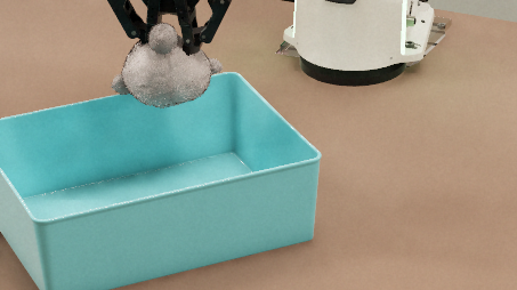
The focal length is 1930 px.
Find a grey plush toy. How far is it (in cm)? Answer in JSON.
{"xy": [145, 78], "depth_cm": 206.6}
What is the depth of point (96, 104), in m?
2.17
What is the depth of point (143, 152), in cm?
221.8
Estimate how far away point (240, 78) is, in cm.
221.4
